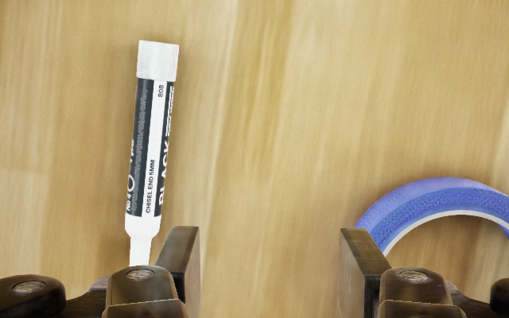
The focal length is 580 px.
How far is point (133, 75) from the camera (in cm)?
28.0
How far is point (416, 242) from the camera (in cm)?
29.3
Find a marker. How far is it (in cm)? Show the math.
Location: (149, 163)
Opposite edges: (130, 152), (166, 156)
Apparent span = √((166 − 130)² + (156 − 152)²) = 36 px
Actual span ≈ 1.7 cm
Distance from the camera = focal length × actual span / apparent span = 580 × 1.7 / 36 = 27.4 cm
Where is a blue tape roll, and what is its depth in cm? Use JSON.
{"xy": [426, 197], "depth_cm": 26.4}
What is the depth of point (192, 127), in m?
0.284
